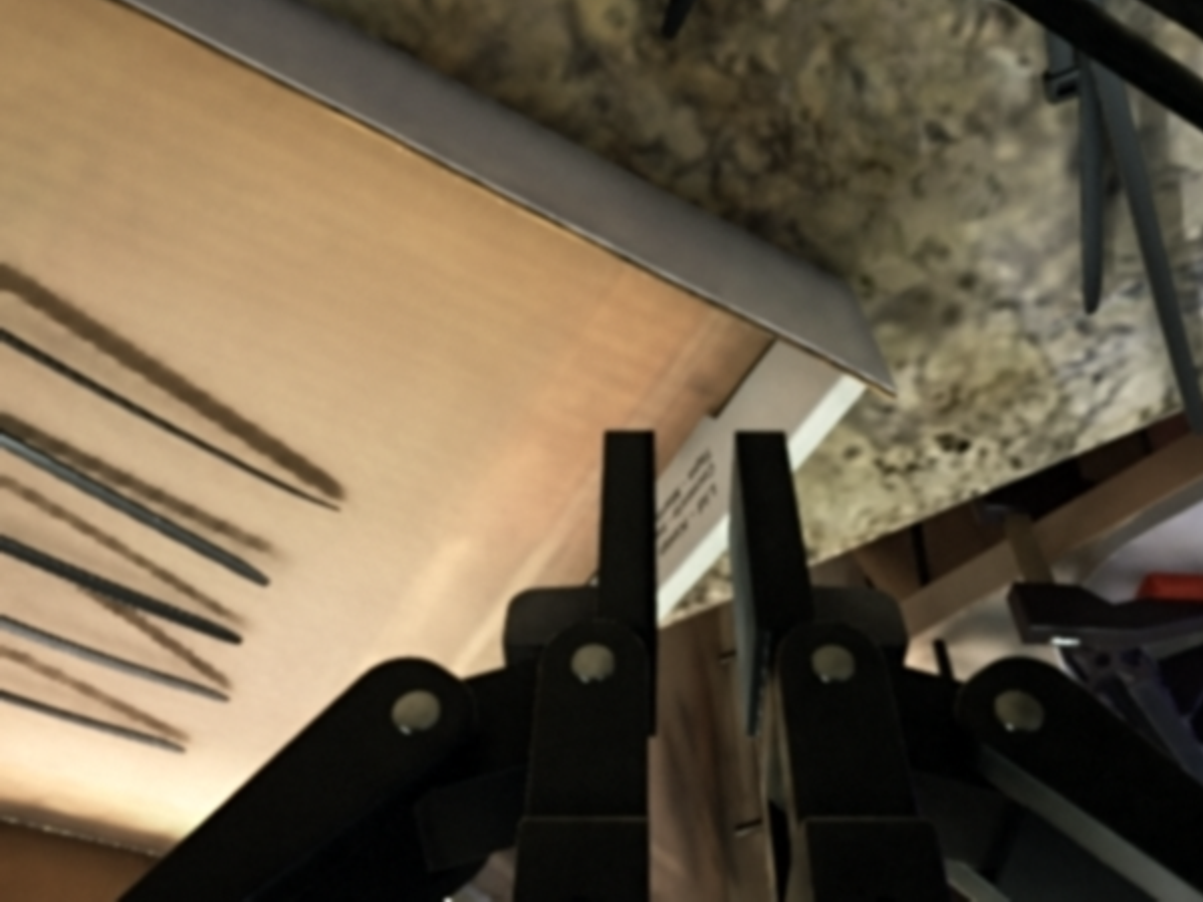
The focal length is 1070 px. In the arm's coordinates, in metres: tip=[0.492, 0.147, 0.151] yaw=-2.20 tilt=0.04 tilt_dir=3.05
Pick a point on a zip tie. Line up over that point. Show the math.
Zip tie: pixel (77, 573)
Where the gripper would land: (670, 213)
Gap right in the image ≈ -0.153 m
Gap up in the image ≈ -0.101 m
Image right, in the arm's axes = (cos(yaw), sin(yaw)) = (cos(-2.20), sin(-2.20)) = (-0.589, -0.808)
Image up, in the arm's axes = (-sin(yaw), cos(yaw)) = (0.808, -0.589)
Move = gap right * image right + gap up * image up = -0.153 * (-0.589, -0.808) + (-0.101) * (0.808, -0.589) = (0.009, 0.183) m
Goal = tip + move = (0.492, 0.147) + (0.009, 0.183) = (0.501, 0.330) m
Length of the move = sqrt(0.009^2 + 0.183^2) = 0.183 m
Lined up to begin with (within 0.02 m)? 0.183 >= 0.02, so no
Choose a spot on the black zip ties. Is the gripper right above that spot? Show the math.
Black zip ties: pixel (1095, 95)
Where the gripper would land: (670, 213)
Gap right in the image ≈ 0.083 m
Gap up in the image ≈ 0.024 m
Image right, in the arm's axes = (cos(yaw), sin(yaw)) = (cos(-2.20), sin(-2.20)) = (-0.589, -0.808)
Image up, in the arm's axes = (-sin(yaw), cos(yaw)) = (0.808, -0.589)
Move = gap right * image right + gap up * image up = 0.083 * (-0.589, -0.808) + 0.024 * (0.808, -0.589) = (-0.029, -0.081) m
Goal = tip + move = (0.492, 0.147) + (-0.029, -0.081) = (0.463, 0.066) m
Length of the move = sqrt((-0.029)^2 + (-0.081)^2) = 0.086 m
Lined up (within 0.02 m)? 0.086 >= 0.02, so no
